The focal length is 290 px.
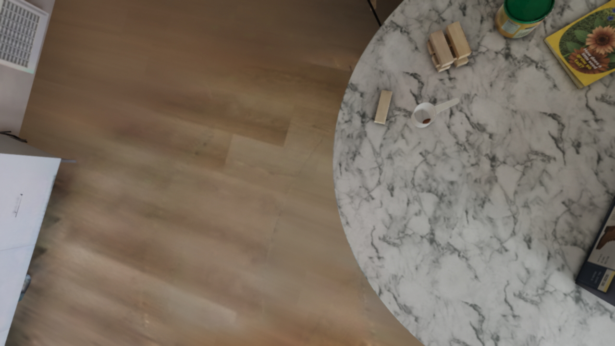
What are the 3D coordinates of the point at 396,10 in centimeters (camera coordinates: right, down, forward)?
(21.1, -38.8, 69.6)

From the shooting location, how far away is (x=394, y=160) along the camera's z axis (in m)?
0.684

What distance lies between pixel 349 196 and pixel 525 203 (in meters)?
0.373

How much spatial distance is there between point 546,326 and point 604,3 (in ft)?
2.234

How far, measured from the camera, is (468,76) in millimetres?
656

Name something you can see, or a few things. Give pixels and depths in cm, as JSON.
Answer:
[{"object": "wooden block", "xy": [436, 44], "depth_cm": 62.8}, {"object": "tin", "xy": [510, 27], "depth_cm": 60.9}, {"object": "cloudy plastic scoop", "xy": [418, 119], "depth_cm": 67.5}]

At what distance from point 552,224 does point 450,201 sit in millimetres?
201

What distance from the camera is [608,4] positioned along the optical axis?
0.596 meters

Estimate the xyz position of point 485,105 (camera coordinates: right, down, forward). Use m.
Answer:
(0.395, -0.148, 0.646)

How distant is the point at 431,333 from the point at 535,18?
27.09 inches

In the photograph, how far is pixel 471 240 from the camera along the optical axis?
64.2 cm

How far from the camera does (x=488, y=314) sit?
63.0 centimetres

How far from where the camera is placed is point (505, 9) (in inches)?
22.89

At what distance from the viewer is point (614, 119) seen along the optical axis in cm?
59.4

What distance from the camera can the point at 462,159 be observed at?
652 millimetres
